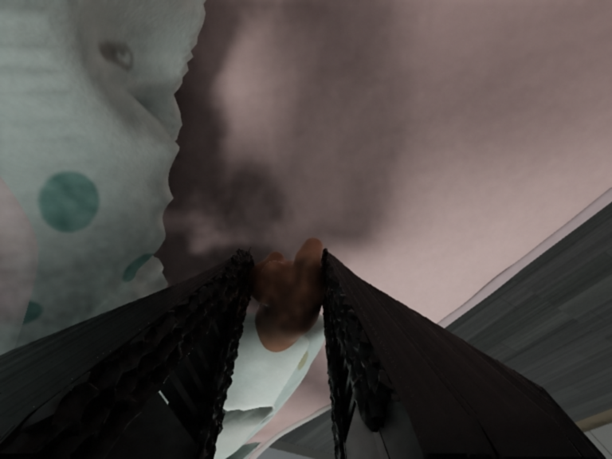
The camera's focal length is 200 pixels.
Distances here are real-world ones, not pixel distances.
distance pixel <393, 64> and pixel <573, 99> -> 88 mm.
So how far away from us is pixel <393, 64> in this picture? -> 88 mm.
How far do you reckon pixel <154, 111> is from pixel <368, 226>? -> 113 mm.
What is the distance between the camera and pixel <364, 218>? -> 121 mm.
